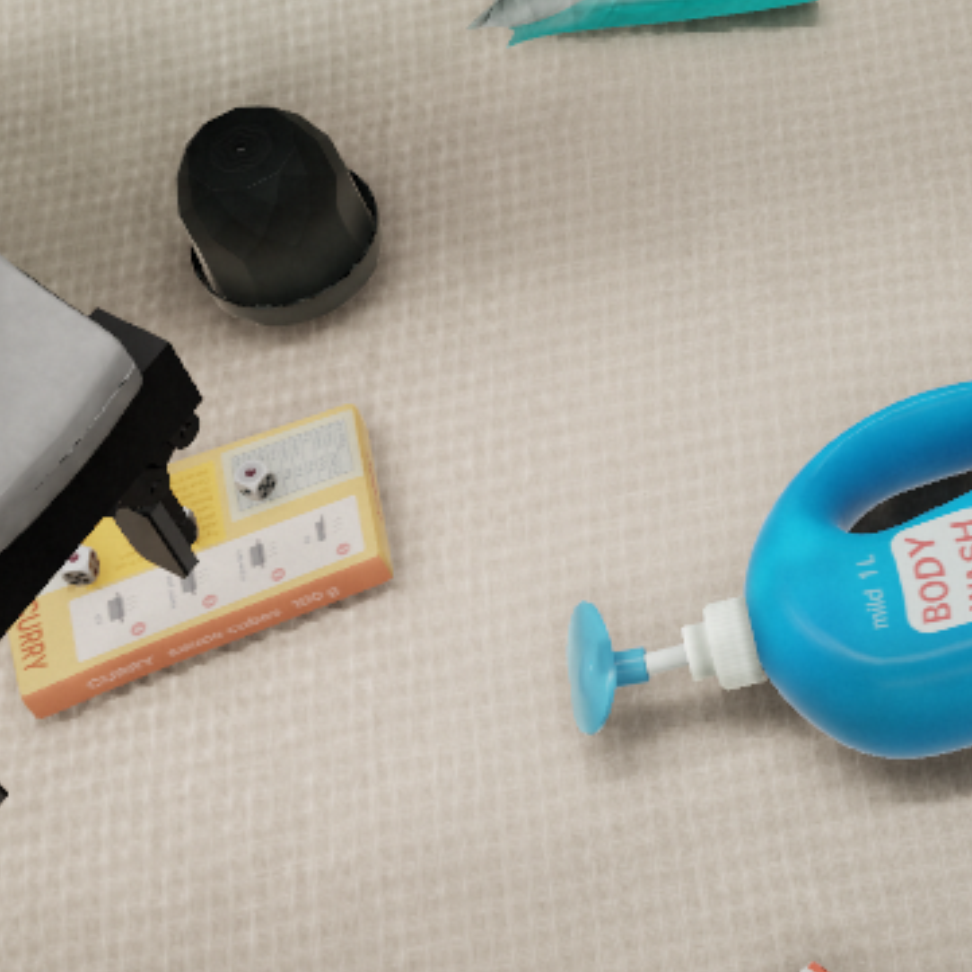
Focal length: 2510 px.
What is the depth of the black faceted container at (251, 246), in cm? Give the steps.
Actual size ≈ 8.2 cm
Edge pixels: (222, 113), (313, 295)
Size in pixels = sqrt((313 - 222)^2 + (295 - 113)^2) = 203 px
Depth = focal length * actual size / size in pixels = 2510 * 8.2 / 203 = 101.4 cm
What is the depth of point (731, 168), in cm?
107.7
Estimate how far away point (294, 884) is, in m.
0.918
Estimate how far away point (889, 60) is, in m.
1.098
